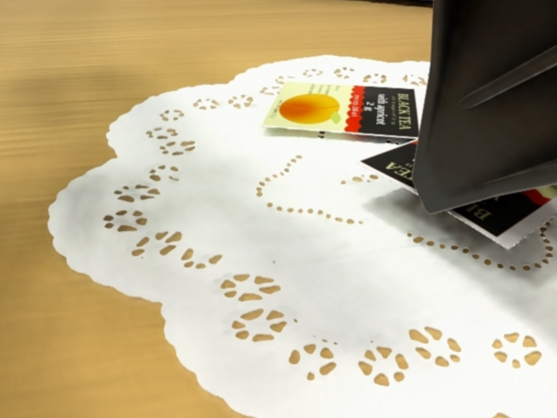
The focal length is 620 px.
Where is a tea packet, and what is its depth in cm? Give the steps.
Position in the image: (357, 116)
Edge pixels: (273, 102), (420, 112)
Apparent size = sqrt((420 - 273)^2 + (112 - 102)^2) = 147 px
Physical size ≈ 6.3 cm
Distance = focal length * physical size / apparent size = 620 * 6.3 / 147 = 26.6 cm
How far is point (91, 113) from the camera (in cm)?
26.7
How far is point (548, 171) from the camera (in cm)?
12.9
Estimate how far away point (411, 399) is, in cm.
14.0
